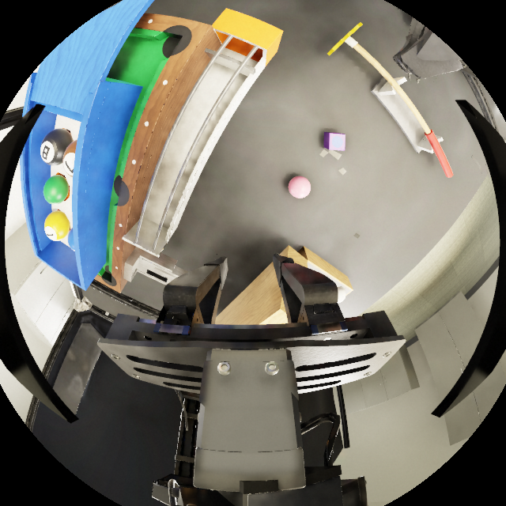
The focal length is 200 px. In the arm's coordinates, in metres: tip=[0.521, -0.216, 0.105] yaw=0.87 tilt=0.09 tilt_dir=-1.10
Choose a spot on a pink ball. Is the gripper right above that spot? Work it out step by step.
Pink ball: at (299, 189)
Where the gripper would land: (253, 198)
Gap right in the picture ≈ 0.058 m
Gap up in the picture ≈ 0.027 m
Picture right, in the arm's axes = (cos(yaw), sin(yaw)) = (cos(0.87), sin(0.87)) = (0.645, 0.764)
Picture up, in the arm's axes = (-sin(yaw), cos(yaw)) = (-0.764, 0.645)
Move = gap right × picture right + gap up × picture up = 0.058 × (0.645, 0.764) + 0.027 × (-0.764, 0.645) = (0.017, 0.062) m
Goal = tip + move = (0.521, -0.216) + (0.017, 0.062) = (0.538, -0.154) m
Length of the move = √(0.017² + 0.062²) = 0.064 m
Lined up (within 0.02 m)? 0.064 ≥ 0.02, so no
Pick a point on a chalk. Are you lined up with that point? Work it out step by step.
Chalk: at (335, 144)
Where the gripper would land: (253, 198)
Gap right in the picture ≈ 0.102 m
Gap up in the picture ≈ 0.089 m
Picture right, in the arm's axes = (cos(yaw), sin(yaw)) = (cos(0.87), sin(0.87)) = (0.645, 0.764)
Picture up, in the arm's axes = (-sin(yaw), cos(yaw)) = (-0.764, 0.645)
Move = gap right × picture right + gap up × picture up = 0.102 × (0.645, 0.764) + 0.089 × (-0.764, 0.645) = (-0.002, 0.135) m
Goal = tip + move = (0.521, -0.216) + (-0.002, 0.135) = (0.519, -0.081) m
Length of the move = √((-0.002)² + 0.135²) = 0.135 m
Lined up (within 0.02 m)? 0.135 ≥ 0.02, so no
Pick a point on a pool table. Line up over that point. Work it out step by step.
Pool table: at (201, 95)
Where the gripper would land: (253, 198)
Gap right in the picture ≈ -0.041 m
Gap up in the picture ≈ 0.135 m
Picture right, in the arm's axes = (cos(yaw), sin(yaw)) = (cos(0.87), sin(0.87)) = (0.645, 0.764)
Picture up, in the arm's axes = (-sin(yaw), cos(yaw)) = (-0.764, 0.645)
Move = gap right × picture right + gap up × picture up = -0.041 × (0.645, 0.764) + 0.135 × (-0.764, 0.645) = (-0.130, 0.056) m
Goal = tip + move = (0.521, -0.216) + (-0.130, 0.056) = (0.391, -0.160) m
Length of the move = √((-0.130)² + 0.056²) = 0.142 m
Lined up to begin with (within 0.02 m)? 0.142 ≥ 0.02, so no
